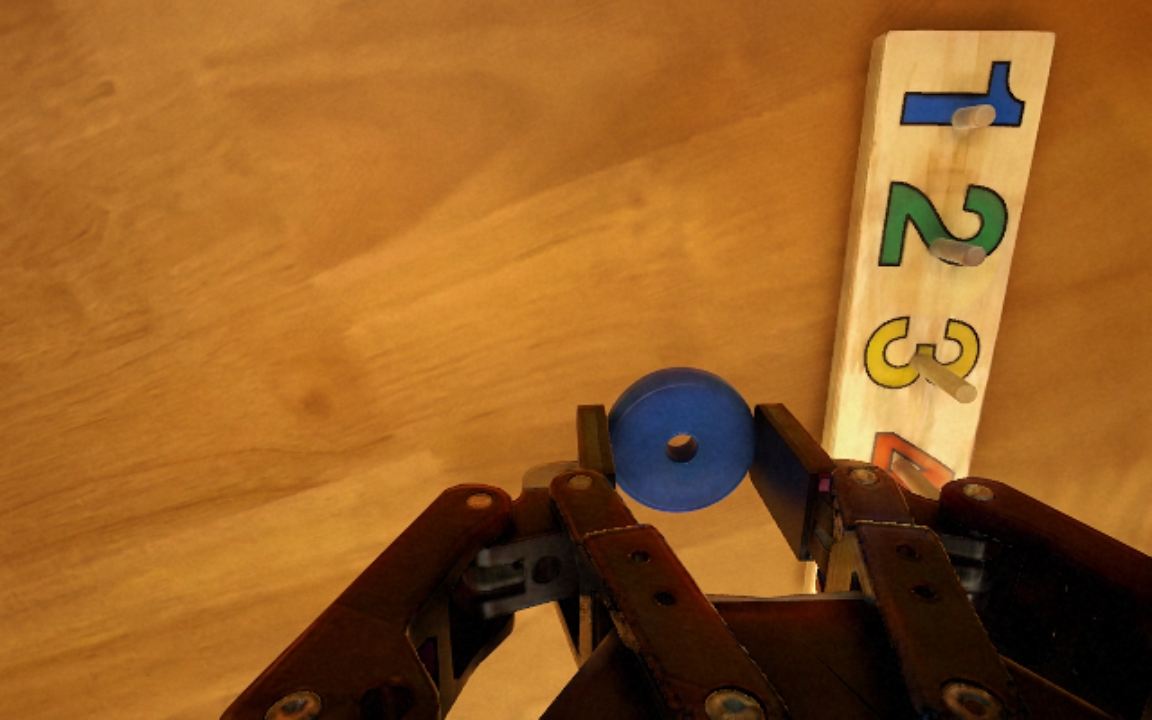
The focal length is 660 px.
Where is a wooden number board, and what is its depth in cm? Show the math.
Position in the image: (891, 328)
Opposite edges: (848, 239), (1009, 269)
Span in the image = √((1009 − 848)² + (269 − 239)²) = 164 px
Actual span ≈ 5.6 cm
Distance = focal length × actual span ÷ span in the image = 660 × 5.6 ÷ 164 = 22.5 cm
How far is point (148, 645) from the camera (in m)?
0.282
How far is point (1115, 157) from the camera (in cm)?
22.7
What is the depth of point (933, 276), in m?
0.227
